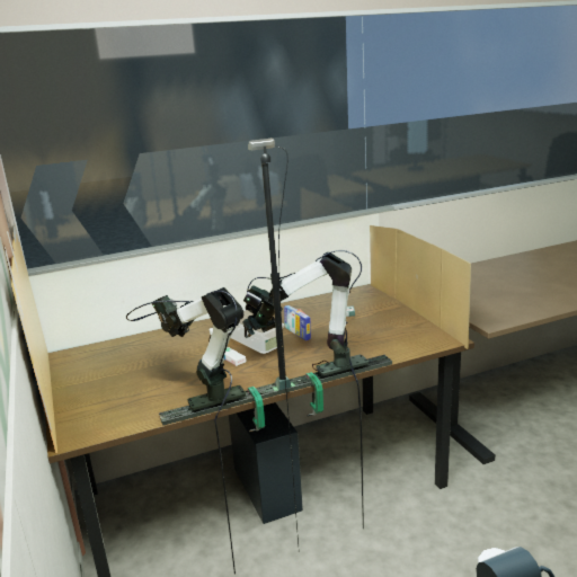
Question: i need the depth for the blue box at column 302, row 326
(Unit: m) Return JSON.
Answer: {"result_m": 2.6}

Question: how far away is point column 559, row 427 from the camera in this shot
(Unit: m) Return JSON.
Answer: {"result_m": 3.2}

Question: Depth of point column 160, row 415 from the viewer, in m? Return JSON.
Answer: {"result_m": 2.1}

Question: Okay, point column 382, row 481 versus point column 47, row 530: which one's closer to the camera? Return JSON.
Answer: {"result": "point column 47, row 530"}

